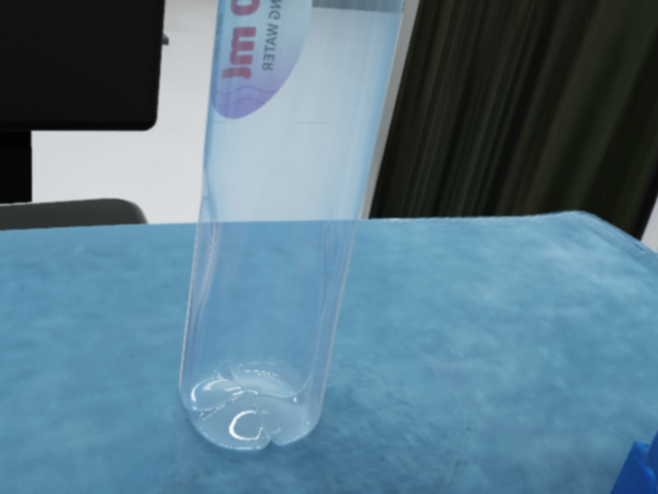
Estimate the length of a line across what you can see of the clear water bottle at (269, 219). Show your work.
Real size ≈ 5.9 cm
Edges: (198, 213), (356, 228)
Size in the image = √((356 - 198)² + (228 - 213)²) = 159 px
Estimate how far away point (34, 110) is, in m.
1.00
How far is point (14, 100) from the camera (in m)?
0.99
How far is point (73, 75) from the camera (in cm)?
99.9
